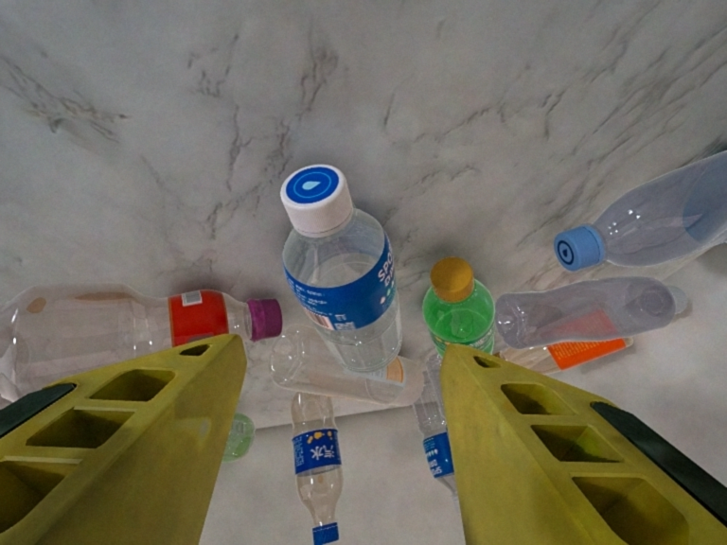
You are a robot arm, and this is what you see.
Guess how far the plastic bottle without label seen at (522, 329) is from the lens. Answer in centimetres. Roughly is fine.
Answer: That's 30 cm.
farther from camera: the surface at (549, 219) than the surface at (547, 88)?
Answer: yes
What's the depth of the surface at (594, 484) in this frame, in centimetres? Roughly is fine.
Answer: Looks like 5 cm.
